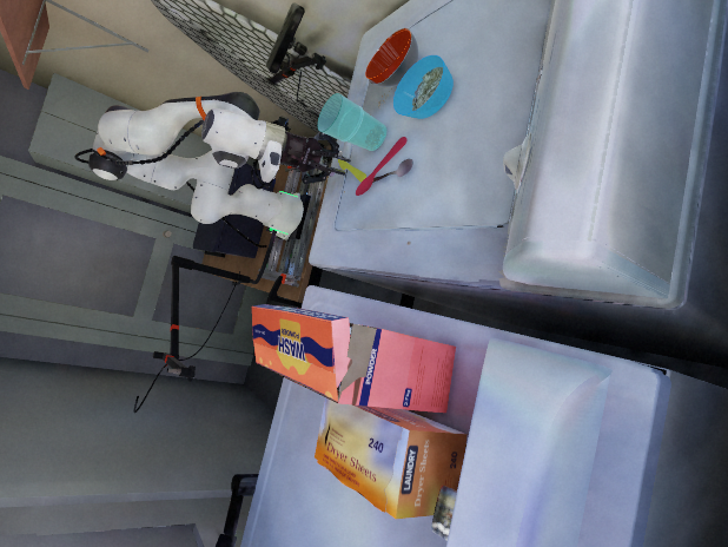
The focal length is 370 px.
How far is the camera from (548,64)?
481 millimetres

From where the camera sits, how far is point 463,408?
61.2 centimetres

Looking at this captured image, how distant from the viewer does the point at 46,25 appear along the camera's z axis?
3.651ft

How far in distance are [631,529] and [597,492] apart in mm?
35

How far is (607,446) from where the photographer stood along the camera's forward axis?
50.0 centimetres

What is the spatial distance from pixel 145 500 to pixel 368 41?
168.5 cm

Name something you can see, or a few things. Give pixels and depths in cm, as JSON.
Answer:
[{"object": "orange bowl", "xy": [398, 46], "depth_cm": 85.3}, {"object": "orange detergent box", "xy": [353, 373], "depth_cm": 49.0}, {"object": "green cup", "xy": [350, 123], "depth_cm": 78.3}]

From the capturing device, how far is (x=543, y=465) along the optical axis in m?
0.396

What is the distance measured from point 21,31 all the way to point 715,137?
5.579 ft

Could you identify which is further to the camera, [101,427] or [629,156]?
[101,427]

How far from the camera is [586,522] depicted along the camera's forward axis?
496 millimetres

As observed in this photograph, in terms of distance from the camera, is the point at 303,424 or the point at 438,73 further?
the point at 303,424

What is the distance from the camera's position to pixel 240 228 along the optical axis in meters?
1.530

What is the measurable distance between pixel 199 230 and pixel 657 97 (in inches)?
65.07

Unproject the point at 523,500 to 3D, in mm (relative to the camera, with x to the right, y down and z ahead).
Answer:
(117, 197, 388)

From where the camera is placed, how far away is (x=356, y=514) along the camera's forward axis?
692 mm

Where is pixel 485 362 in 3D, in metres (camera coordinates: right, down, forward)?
(0.109, 0.095, 0.468)
